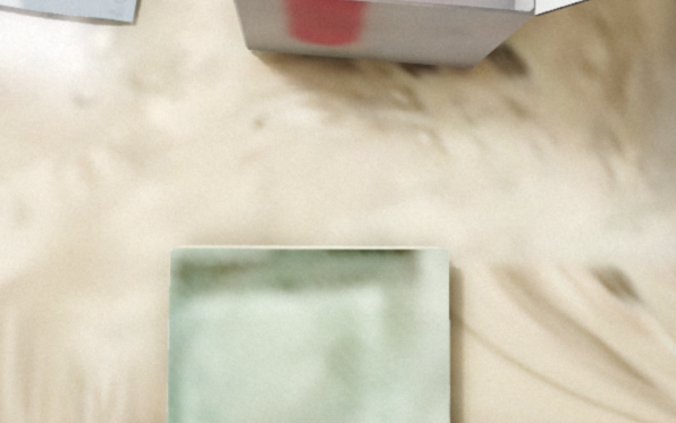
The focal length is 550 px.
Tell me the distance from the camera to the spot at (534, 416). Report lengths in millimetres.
179 millimeters

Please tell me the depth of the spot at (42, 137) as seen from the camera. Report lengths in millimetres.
168 millimeters

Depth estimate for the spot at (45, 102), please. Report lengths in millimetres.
169 millimeters

